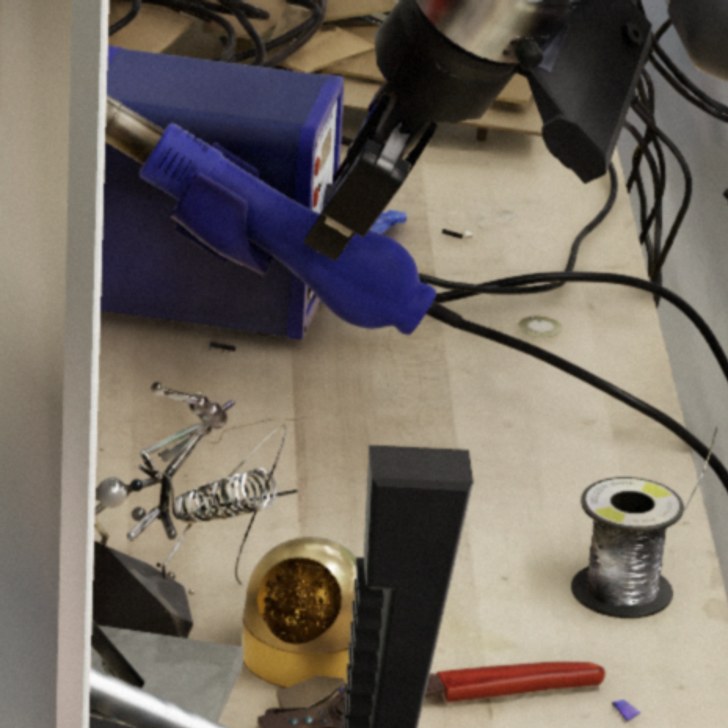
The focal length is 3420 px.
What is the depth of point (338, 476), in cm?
191.5
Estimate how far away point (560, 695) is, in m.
1.739
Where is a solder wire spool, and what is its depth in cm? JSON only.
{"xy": [617, 564], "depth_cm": 180.4}
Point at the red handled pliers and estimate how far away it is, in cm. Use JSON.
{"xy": [465, 680], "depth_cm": 172.1}
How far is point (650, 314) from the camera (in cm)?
212.9
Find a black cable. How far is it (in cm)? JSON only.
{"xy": [532, 291], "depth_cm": 211.2}
